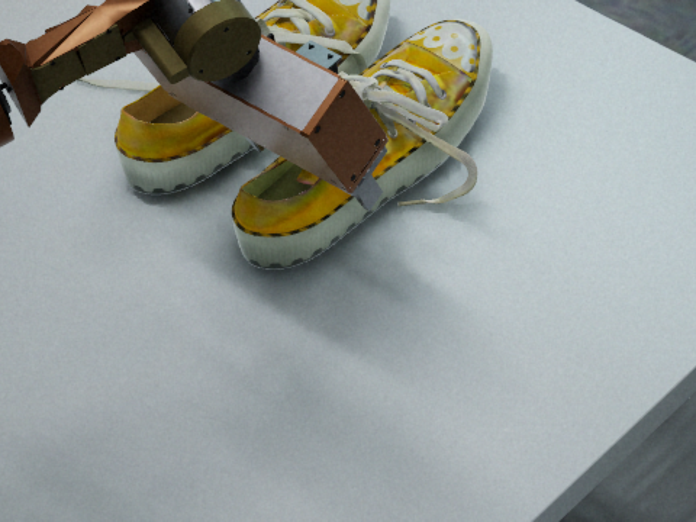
I want to know how far pixel (255, 166) is from pixel (512, 32). Report lengths in centimeters. Answer in a sentence.
=> The Euclidean distance from pixel (255, 166) to pixel (512, 32) measures 22 centimeters.
how far away is pixel (255, 166) from the camera in this shot
Report lengths in centimeters. Answer in a sentence.
=> The range from the camera to pixel (255, 166) is 204 centimeters.
I'm trying to figure out if pixel (419, 511) or pixel (122, 87) is closer to the camera. Which? Answer in a sentence.
=> Between pixel (419, 511) and pixel (122, 87), the one more in the foreground is pixel (419, 511).
